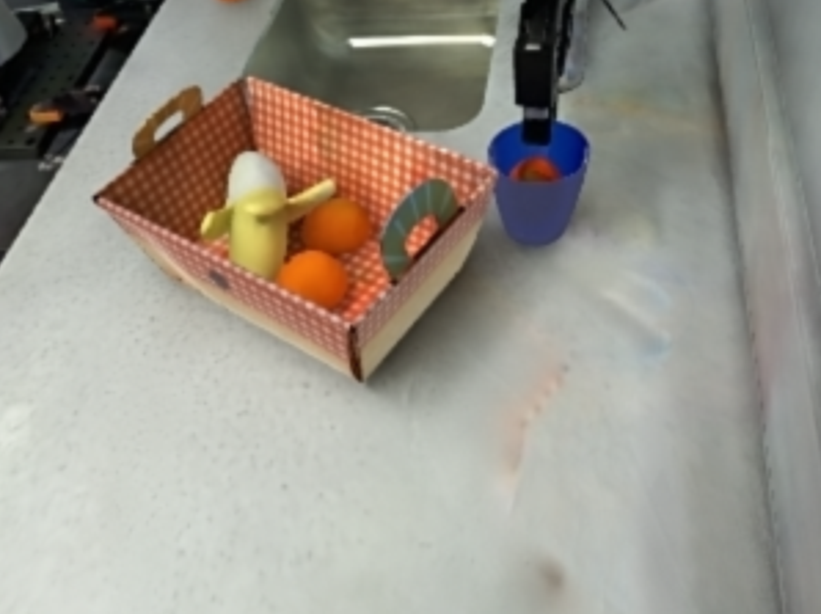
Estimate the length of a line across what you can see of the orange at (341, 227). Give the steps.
Physical span: about 5.5 cm
Endpoints: (303, 227), (371, 227)
Apparent span = 371 - 303 = 68 px
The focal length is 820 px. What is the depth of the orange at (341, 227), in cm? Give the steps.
Distance from the camera = focal length * physical span / apparent span = 820 * 5.5 / 68 = 66.3 cm
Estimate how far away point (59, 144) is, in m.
0.967
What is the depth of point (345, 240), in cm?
66.6
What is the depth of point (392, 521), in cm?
53.4
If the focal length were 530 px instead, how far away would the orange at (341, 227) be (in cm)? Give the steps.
Distance from the camera = focal length * physical span / apparent span = 530 * 5.5 / 68 = 42.9 cm
